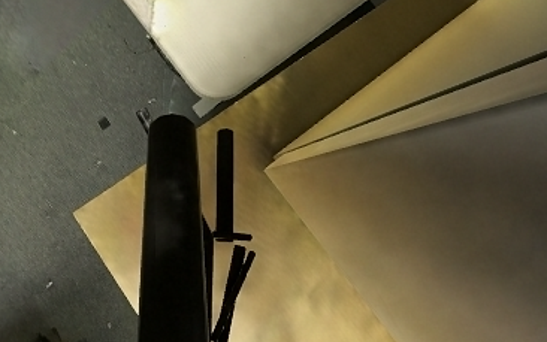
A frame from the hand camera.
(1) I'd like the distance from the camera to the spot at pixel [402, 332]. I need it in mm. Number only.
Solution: 265
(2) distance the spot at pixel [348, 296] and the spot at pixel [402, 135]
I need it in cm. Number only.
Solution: 25.4
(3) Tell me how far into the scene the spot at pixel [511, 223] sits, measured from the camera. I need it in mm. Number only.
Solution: 110
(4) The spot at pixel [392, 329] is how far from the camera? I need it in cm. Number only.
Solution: 28.2
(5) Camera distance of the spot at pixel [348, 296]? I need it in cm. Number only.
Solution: 34.1
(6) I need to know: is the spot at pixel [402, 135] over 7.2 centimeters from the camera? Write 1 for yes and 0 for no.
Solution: 1
